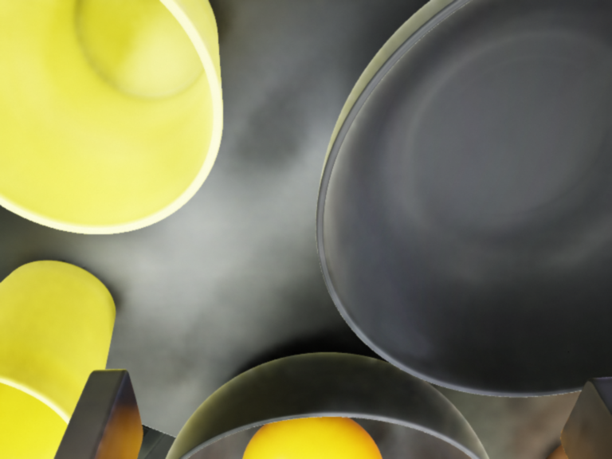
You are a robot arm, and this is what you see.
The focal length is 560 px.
> Which of the surface at (84, 237) and the surface at (206, 115) is at the greater distance from the camera?
Looks like the surface at (84, 237).
> ok so the surface at (62, 79) and the surface at (171, 418), which one is further away from the camera in this shot
That would be the surface at (171, 418).
> Estimate the distance that separates the surface at (234, 1) and the surface at (171, 418). [centimeters]
That's roughly 23.9 centimetres.
> Tell me the distance between the camera and the surface at (234, 1). [centimeters]
Somewhere near 21.0 centimetres.
> i need the depth for the surface at (190, 115)
[centimeters]
About 19.8 centimetres from the camera.
> How far is the surface at (527, 74) from where the picture was taken (centimeters)?
I'd estimate 21.9 centimetres.
